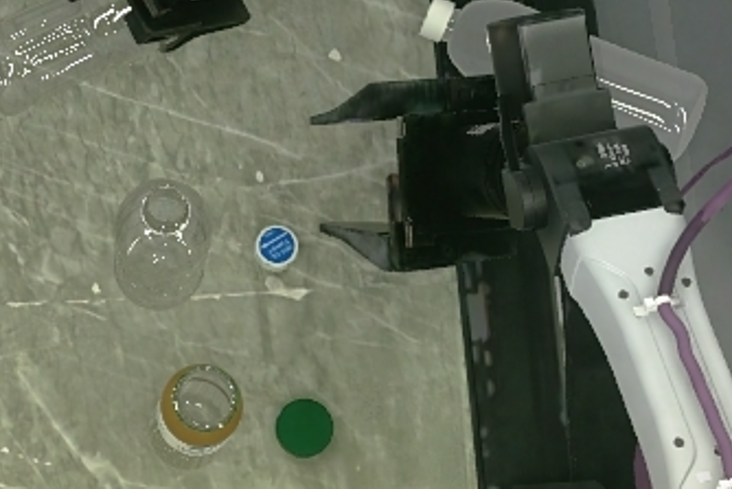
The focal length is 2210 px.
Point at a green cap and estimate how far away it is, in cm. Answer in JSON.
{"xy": [299, 435], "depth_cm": 151.3}
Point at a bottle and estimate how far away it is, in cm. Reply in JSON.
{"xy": [180, 439], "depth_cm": 138.5}
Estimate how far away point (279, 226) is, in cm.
155.3
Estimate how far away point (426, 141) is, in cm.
134.3
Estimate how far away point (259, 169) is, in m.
1.581
